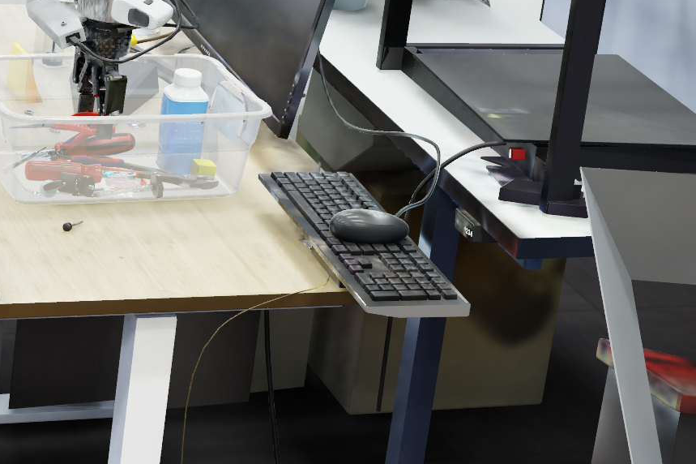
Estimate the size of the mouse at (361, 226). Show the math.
Physical size ≈ 10.7 cm
Opposite edges: (329, 226), (408, 226)
Size in pixels = 408 − 329 = 79 px
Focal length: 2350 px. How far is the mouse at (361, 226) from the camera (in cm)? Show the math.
Distance from the camera = focal length × physical size / size in pixels = 2350 × 10.7 / 79 = 318.3 cm
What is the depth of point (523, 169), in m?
3.381
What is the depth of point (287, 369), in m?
4.584
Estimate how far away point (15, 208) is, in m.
3.220
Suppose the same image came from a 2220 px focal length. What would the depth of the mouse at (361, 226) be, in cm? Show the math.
Distance from the camera = focal length × physical size / size in pixels = 2220 × 10.7 / 79 = 300.7 cm
